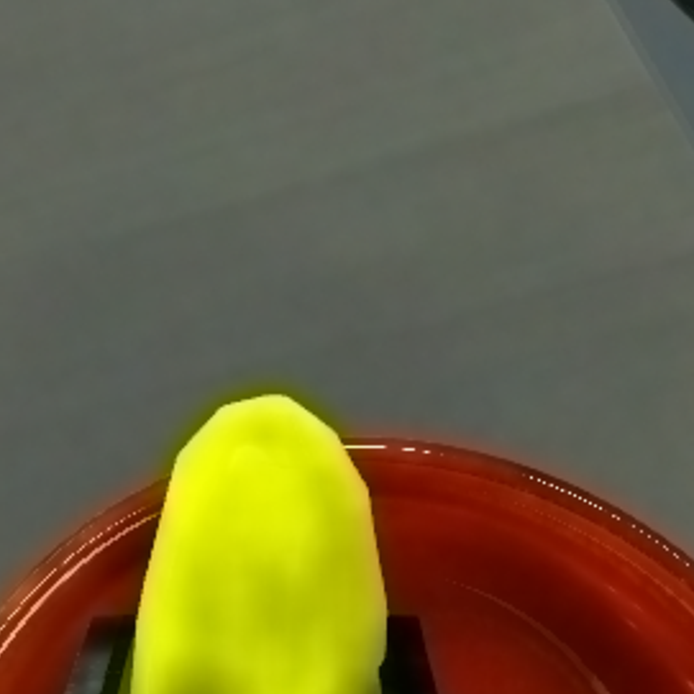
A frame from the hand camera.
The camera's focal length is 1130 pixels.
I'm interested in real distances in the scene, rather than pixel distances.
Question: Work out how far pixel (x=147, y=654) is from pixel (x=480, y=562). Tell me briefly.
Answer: ~0.092 metres

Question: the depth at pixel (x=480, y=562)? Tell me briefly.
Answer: Around 0.220 metres.

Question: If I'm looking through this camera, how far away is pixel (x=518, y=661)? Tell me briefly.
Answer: Somewhere near 0.230 metres.

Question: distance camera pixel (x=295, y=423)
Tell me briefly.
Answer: 0.140 metres from the camera.

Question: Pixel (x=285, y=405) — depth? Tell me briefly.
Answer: Estimated at 0.142 metres.

